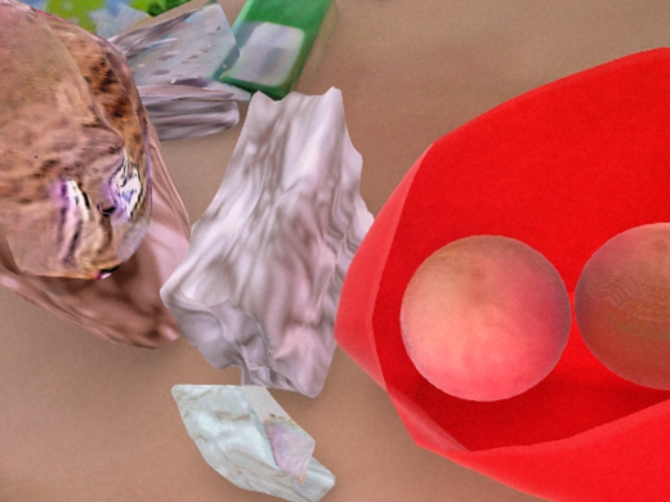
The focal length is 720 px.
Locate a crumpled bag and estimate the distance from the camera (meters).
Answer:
(266, 216), 0.304 meters

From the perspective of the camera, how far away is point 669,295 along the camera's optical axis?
9.80 inches

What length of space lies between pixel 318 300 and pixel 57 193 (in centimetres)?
12.4

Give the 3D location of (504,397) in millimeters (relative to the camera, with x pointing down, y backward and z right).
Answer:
(57, -282, 66)

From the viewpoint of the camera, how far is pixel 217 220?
0.313 m

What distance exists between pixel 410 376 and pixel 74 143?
0.592 feet

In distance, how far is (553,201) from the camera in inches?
12.63

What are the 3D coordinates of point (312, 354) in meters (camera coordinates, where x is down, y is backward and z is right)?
(0.047, -0.328, -0.010)

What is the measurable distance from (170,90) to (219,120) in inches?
1.57

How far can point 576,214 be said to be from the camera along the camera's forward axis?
321mm

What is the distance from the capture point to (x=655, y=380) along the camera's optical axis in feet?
0.854

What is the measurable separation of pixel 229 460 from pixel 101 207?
0.411 feet

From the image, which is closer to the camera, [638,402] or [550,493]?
[550,493]

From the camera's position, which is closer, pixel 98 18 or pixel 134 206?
pixel 134 206

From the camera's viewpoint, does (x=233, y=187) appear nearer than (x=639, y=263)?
No

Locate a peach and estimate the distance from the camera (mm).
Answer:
(517,316), 266 mm

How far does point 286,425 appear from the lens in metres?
0.274

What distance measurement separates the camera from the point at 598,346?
0.881ft

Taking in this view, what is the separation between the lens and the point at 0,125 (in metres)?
0.305
